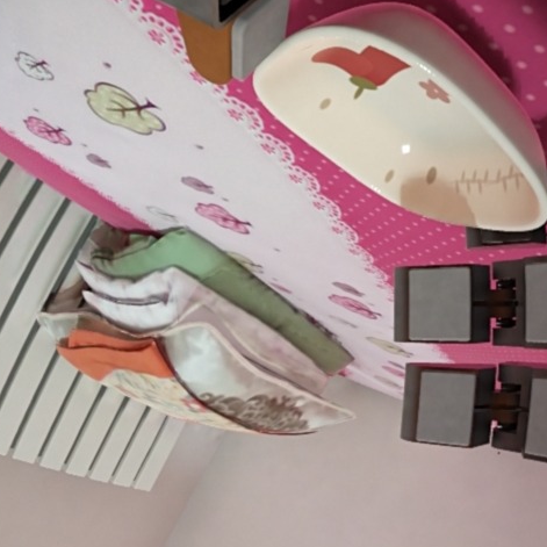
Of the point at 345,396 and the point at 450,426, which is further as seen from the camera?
the point at 345,396

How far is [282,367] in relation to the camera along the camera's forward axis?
0.87 m

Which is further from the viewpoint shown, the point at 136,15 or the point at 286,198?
the point at 286,198

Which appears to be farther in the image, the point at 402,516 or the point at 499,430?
the point at 402,516

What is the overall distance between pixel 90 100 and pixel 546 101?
36.0 cm

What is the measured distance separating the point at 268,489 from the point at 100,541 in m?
0.60

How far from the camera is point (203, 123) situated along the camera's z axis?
330 millimetres

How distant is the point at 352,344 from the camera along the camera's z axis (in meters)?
0.97

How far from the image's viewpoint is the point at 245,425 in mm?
794

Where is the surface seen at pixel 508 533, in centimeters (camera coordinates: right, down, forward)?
(58.8, 63.2, 88.5)

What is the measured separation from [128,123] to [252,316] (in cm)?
47.7

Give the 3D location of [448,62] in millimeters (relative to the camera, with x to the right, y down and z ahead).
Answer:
(44, -52, 98)

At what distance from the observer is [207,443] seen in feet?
4.92

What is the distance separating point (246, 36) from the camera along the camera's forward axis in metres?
0.10

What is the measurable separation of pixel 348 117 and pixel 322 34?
85 millimetres

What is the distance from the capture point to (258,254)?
633 millimetres

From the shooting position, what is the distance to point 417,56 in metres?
0.09
